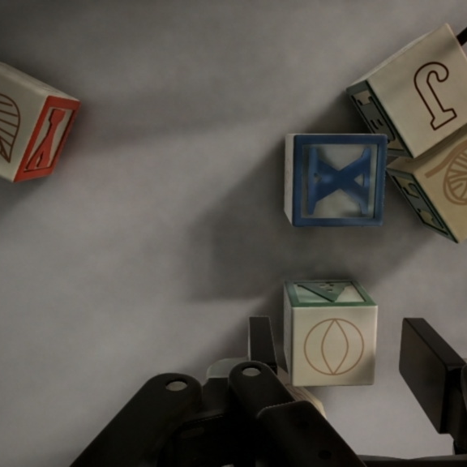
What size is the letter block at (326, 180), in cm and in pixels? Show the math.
Actual size ≈ 3.6 cm
Edge pixels: (284, 180), (384, 180)
Size in pixels = 384 - 284 = 100 px
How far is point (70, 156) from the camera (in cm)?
17.7
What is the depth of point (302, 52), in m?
0.173
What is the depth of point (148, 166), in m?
0.179
